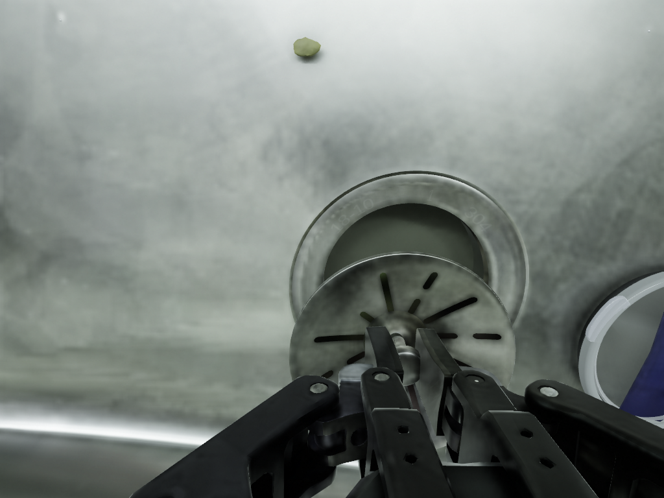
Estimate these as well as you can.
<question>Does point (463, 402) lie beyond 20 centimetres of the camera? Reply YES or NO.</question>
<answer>NO</answer>
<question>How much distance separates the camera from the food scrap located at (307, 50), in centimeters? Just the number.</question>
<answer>17.6</answer>
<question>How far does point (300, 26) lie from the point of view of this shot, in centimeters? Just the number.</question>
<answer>17.8</answer>
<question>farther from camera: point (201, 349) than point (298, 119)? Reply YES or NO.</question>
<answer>YES</answer>
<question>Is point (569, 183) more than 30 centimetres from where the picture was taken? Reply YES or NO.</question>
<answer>NO</answer>
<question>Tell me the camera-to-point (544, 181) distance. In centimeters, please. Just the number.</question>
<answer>20.0</answer>
